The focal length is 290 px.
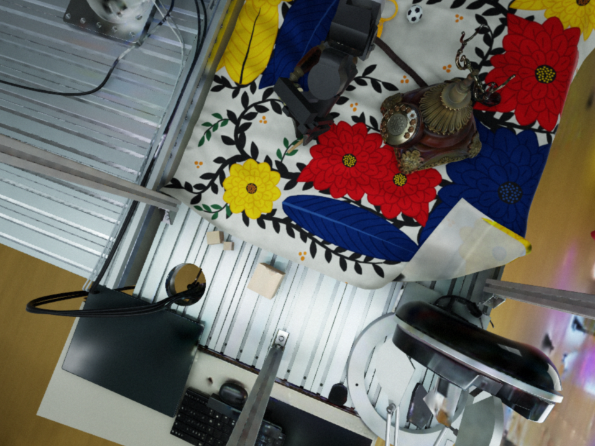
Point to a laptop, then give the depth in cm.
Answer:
(161, 364), 65.1 cm

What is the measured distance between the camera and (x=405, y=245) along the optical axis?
0.649m

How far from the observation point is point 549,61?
67.0 centimetres

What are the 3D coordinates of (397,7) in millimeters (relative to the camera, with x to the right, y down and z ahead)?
(247, -532, 712)

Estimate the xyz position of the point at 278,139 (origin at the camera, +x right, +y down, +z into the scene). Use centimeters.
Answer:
(-4.5, -20.4, 70.3)

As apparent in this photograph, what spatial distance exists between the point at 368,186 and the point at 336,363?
408 mm

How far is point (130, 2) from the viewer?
0.653 metres

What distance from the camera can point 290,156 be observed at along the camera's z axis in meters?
0.697

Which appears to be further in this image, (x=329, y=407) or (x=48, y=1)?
(x=48, y=1)

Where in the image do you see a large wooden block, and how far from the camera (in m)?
(267, 281), 0.613 m

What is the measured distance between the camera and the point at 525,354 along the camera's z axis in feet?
1.270

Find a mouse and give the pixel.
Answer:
(241, 396)

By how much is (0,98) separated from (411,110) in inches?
37.89

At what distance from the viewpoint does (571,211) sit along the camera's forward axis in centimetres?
133.1

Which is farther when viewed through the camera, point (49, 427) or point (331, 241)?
point (49, 427)

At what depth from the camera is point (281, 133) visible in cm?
70.6

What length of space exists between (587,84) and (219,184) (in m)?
1.830

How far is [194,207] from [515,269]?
1434 mm

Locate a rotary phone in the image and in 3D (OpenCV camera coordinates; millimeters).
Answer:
(411, 121), at (229, -205, 579)

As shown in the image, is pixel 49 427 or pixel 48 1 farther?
pixel 49 427

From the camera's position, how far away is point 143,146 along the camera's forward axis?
2.162 feet
